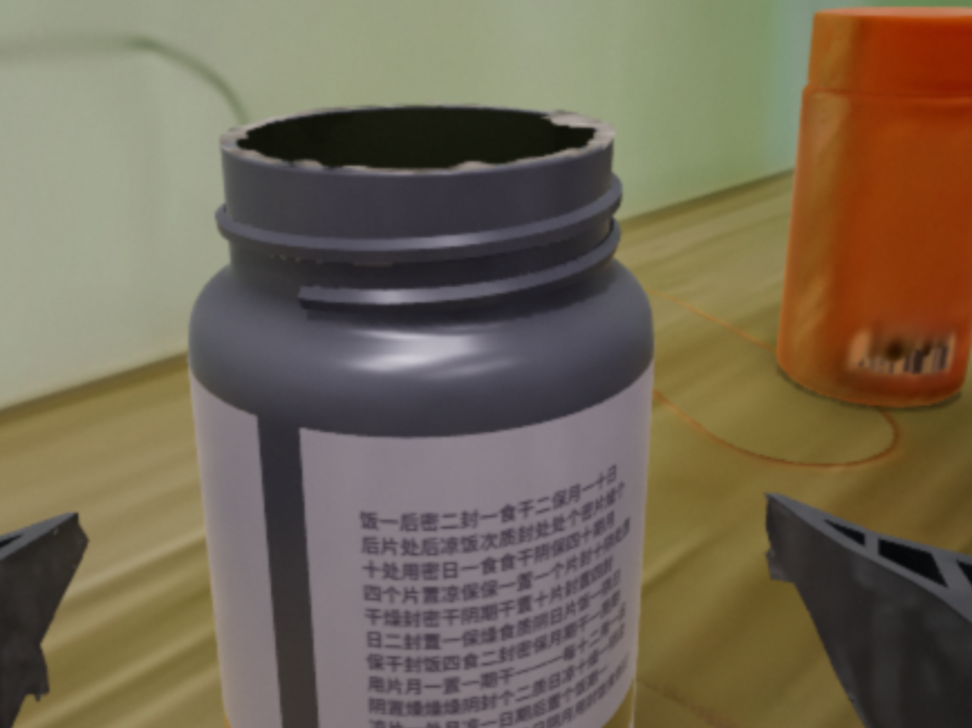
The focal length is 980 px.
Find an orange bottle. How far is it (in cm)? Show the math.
Position in the image: (923, 171)
Edges: (875, 405), (906, 96)
Apparent span = sqrt((906 - 875)^2 + (405 - 96)^2) = 311 px
True span ≈ 8.5 cm
Distance from the camera = focal length * true span / apparent span = 980 * 8.5 / 311 = 26.8 cm
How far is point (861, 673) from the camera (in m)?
0.095
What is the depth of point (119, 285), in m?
0.302
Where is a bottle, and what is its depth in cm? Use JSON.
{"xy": [428, 393], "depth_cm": 8.6}
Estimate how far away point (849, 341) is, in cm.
27.3
